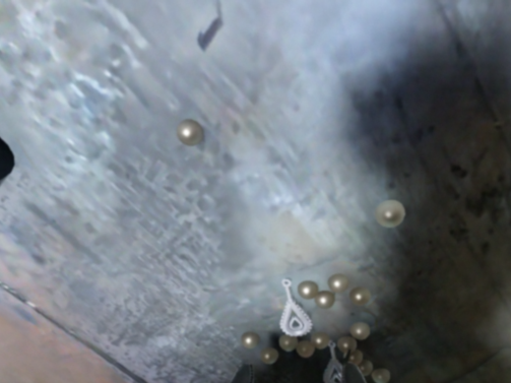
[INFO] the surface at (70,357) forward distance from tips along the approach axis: 1.6 cm
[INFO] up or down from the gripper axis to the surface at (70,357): down
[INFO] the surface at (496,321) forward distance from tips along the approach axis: 2.0 cm
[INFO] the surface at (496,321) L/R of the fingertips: right
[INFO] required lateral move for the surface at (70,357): left
